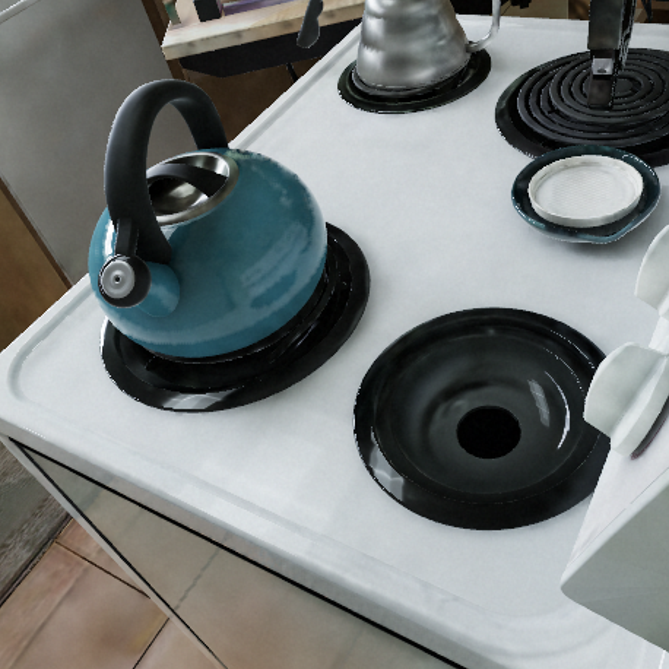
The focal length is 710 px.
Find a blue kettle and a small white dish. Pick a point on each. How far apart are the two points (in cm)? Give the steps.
Blue kettle: pixel (268, 254), depth ≈ 53.0 cm
Small white dish: pixel (554, 189), depth ≈ 64.4 cm
Gap in the image plane ≈ 25.1 cm
Depth gap = 64.4 − 53.0 = 11.4 cm
Straight-line distance = √(gap in the image plane² + depth gap²) = √(25.1² + 11.4²) = 27.6 cm
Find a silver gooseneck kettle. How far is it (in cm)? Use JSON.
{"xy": [425, 47], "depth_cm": 81.0}
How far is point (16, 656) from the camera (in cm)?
136.4
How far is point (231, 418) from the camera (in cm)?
54.5
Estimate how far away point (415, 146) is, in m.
0.767
